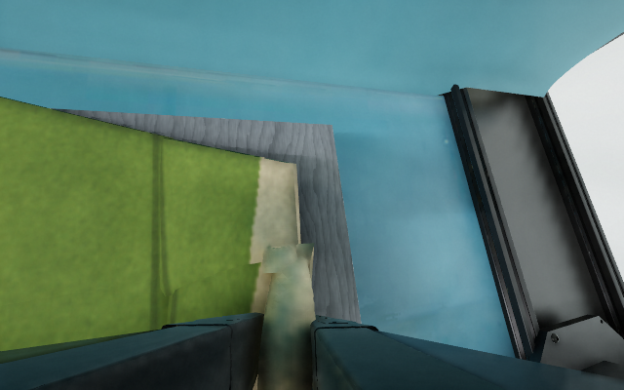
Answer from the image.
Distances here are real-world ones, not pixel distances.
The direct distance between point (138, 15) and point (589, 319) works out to 515mm.
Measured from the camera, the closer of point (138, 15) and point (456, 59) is point (138, 15).
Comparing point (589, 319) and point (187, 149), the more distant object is point (589, 319).
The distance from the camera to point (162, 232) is 93mm.
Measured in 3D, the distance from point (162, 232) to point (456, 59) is 342mm.
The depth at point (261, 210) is 89mm.
